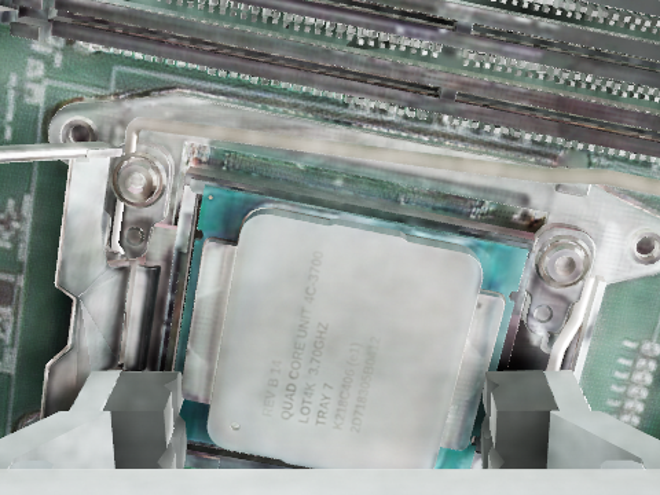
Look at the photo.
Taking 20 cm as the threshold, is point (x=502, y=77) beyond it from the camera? no
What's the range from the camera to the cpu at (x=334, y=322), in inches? About 6.7 in from the camera.
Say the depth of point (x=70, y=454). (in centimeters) Approximately 15.5 cm.
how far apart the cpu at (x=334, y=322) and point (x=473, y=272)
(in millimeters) About 24 mm, straight-line.
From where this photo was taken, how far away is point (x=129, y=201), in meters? Estimated at 0.170 m.
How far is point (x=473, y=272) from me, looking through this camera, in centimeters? I'd estimate 16.7 cm.
